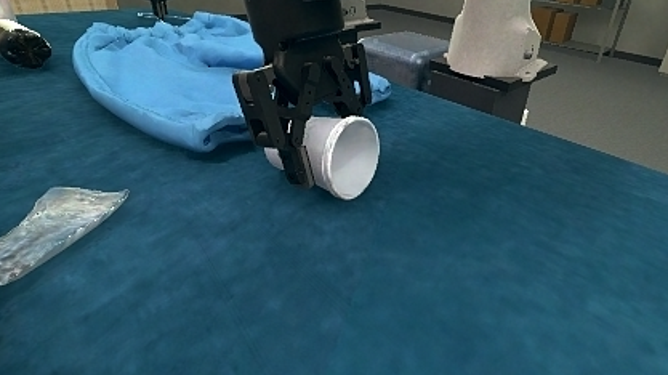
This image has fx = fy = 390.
is the camera less than 19 centimetres away from the white cup at pixel 348,151
(yes/no)
no

depth of the point at 285,143
Report lengths in cm.
31.5

If you measured from the camera, how much farther would the point at 353,5 be than the point at 334,52, in cm?
65.8

How far does the point at 498,20 lie from the point of view of this shot, in cm?
60.6

If you stretched a string from the point at 180,84 straight to the white cup at pixel 348,151, how long would it be, in cm?
31.7

Please determine whether the point at 329,31 is closer to the camera than the point at 180,84. (yes/no)
yes

depth from camera for the point at 396,60
Report lengths in cm.
84.1

